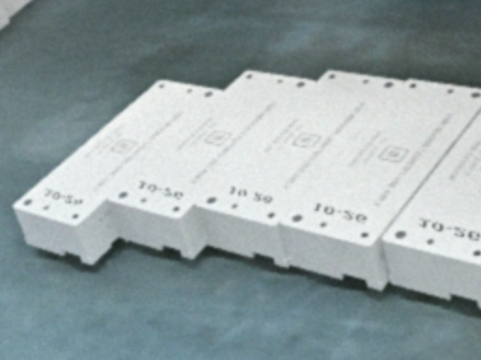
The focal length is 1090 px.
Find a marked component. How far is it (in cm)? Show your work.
Position in the image: (84, 183)
Edges: (40, 247), (201, 86)
Apparent size = √((201 - 40)² + (247 - 86)²) = 228 px
True size ≈ 9.7 cm
Depth = focal length × true size / apparent size = 1090 × 9.7 / 228 = 46.4 cm
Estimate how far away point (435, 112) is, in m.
0.414
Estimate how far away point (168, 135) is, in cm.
44.8
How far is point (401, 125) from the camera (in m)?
0.412
